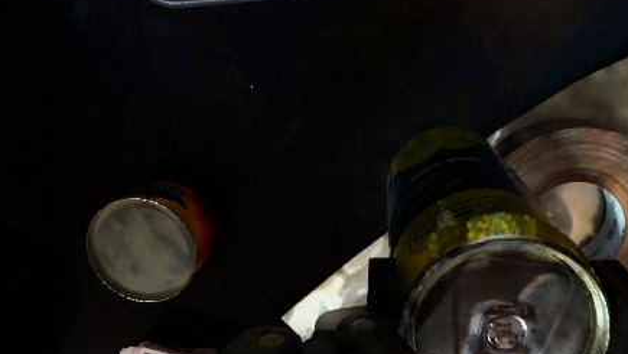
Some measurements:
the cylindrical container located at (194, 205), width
0.102 meters

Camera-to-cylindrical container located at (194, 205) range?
0.474 meters

